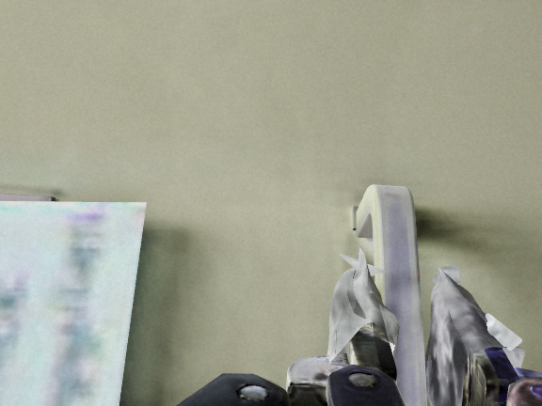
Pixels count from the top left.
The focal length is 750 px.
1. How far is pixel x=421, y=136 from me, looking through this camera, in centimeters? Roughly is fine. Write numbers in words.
twenty-three centimetres
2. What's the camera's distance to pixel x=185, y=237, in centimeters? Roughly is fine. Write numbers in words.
twenty-one centimetres
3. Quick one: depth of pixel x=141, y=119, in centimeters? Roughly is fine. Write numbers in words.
twenty-two centimetres
